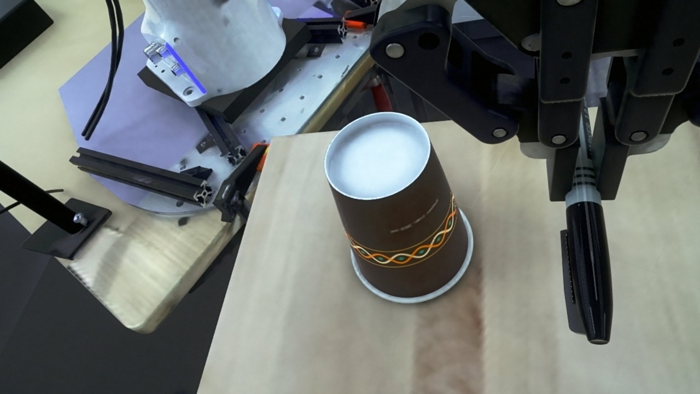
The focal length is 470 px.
[request] The cup at pixel 377,164 is less than 5.4 inches from camera, true?
[reply] no
[request] I want to know how far the spot at pixel 113,243 is from the camera. No need to be exact.
[reply] 23 inches
[request] Check the photo: how much farther is the spot at pixel 386,171 than the spot at pixel 484,14? No need to be exact.
[reply] 5 inches
[request] Not the pixel distance, the real one: how far is the cup at pixel 377,164 from the spot at pixel 611,349? No need to be exact.
[reply] 7 inches
[request] If I drew a straight line from the spot at pixel 113,243 to the spot at pixel 484,14, how long would it be? No need to be exact.
[reply] 23 inches
[request] Out of the spot at pixel 5,337 and the spot at pixel 611,349, which one is the farther away?
[reply] the spot at pixel 5,337
[request] distance from the spot at pixel 5,337 to the spot at pixel 386,171? No need to be exact.
[reply] 73 inches
[request] Less than 5.5 inches from the camera: is that where the spot at pixel 502,275 is?
[reply] no
